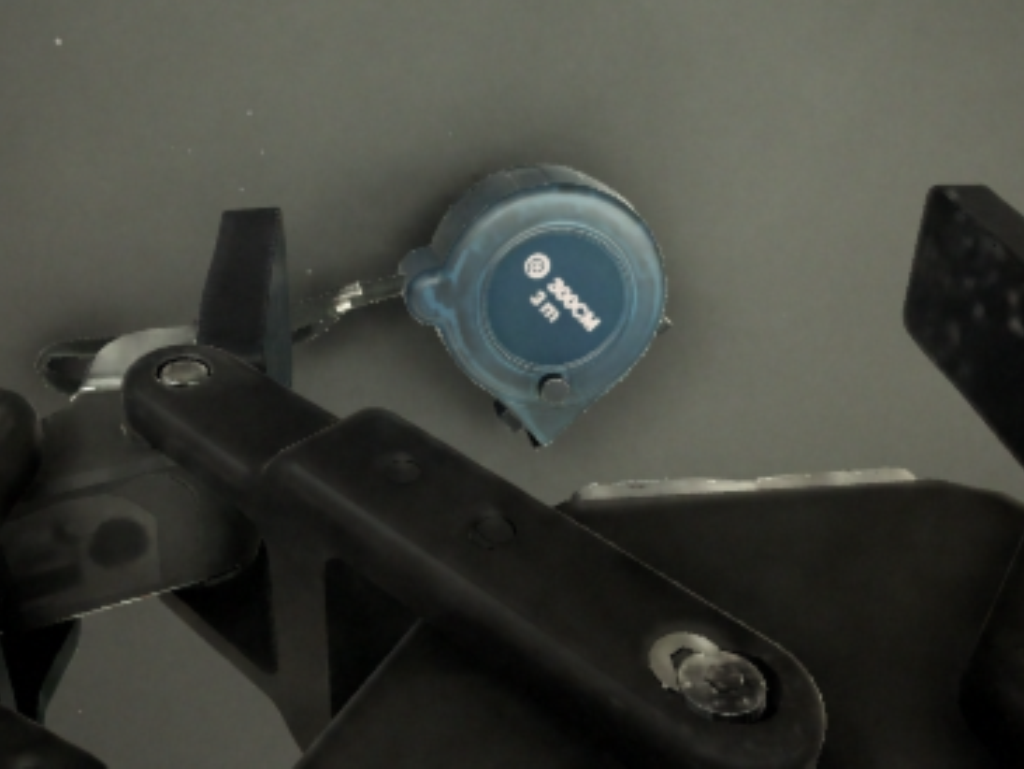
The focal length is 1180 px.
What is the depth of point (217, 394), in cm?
10.7
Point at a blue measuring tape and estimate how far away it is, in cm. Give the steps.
Location: (512, 251)
Endpoints: (434, 232), (564, 429)
Size in the image = sqrt((564 - 434)^2 + (429 - 232)^2) = 236 px
Real size: about 6.3 cm
Distance from the camera = focal length * real size / size in the image = 1180 * 6.3 / 236 = 31.5 cm
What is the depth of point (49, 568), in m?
0.109
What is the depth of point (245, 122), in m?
0.305
